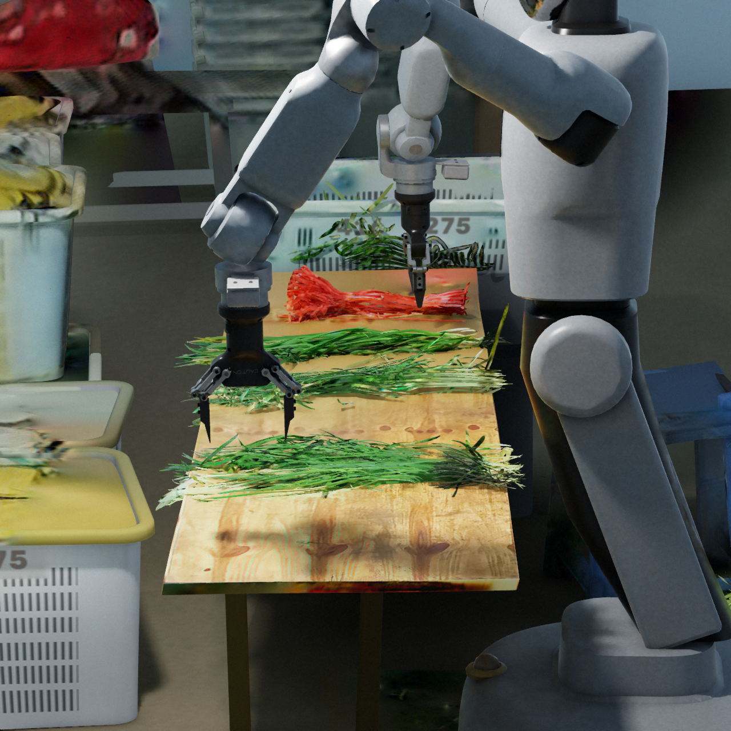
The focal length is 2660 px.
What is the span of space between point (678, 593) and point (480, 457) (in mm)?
346

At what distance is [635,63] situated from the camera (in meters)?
3.601

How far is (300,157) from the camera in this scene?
133.51 inches

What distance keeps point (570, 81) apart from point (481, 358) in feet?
3.018

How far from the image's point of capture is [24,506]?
447.2 centimetres

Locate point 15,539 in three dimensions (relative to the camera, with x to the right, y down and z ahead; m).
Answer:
(-0.570, 0.283, 4.330)

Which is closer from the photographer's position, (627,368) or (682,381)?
(627,368)

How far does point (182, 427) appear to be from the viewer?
6143 mm

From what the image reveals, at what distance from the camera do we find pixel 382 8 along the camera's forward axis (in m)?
3.285

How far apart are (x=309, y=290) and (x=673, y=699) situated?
1184 millimetres

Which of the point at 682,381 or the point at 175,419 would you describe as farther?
the point at 175,419

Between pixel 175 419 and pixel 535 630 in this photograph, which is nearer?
pixel 535 630

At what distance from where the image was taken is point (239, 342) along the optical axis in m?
3.493

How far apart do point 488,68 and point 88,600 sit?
4.620 feet

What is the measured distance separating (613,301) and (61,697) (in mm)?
1284

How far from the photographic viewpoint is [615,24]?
144.12 inches

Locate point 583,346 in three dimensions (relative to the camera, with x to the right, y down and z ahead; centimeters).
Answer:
(30.3, -2.7, 369.7)

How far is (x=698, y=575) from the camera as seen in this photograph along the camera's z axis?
380.9cm

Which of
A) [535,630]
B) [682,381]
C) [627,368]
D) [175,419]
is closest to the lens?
[627,368]

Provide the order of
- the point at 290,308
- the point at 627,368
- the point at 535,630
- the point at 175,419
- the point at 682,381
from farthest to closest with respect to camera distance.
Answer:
the point at 175,419, the point at 682,381, the point at 290,308, the point at 535,630, the point at 627,368

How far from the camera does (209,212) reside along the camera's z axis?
11.333ft

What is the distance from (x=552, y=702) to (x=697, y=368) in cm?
133.6

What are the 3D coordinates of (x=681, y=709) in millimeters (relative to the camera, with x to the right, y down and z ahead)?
(454, 493, 3817)
